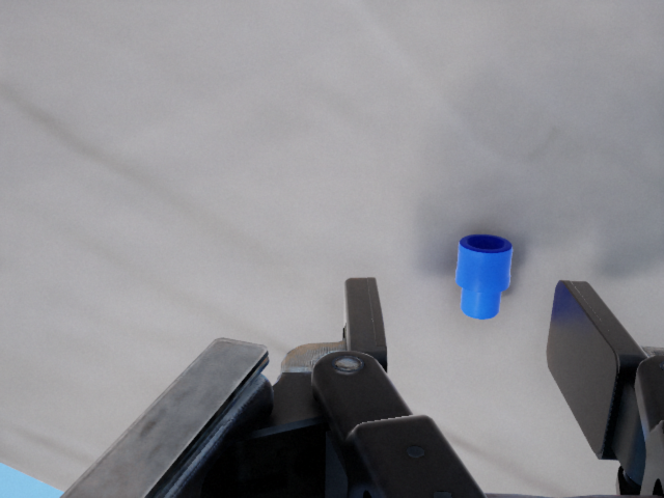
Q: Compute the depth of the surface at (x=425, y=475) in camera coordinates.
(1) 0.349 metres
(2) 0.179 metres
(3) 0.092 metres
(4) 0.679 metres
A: 3
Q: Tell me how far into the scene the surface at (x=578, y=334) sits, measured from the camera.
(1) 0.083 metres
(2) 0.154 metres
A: 2
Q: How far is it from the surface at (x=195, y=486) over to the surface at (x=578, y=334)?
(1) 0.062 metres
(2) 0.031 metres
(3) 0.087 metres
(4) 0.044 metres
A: 3
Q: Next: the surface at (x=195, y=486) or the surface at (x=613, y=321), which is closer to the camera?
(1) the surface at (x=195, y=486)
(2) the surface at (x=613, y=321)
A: 1
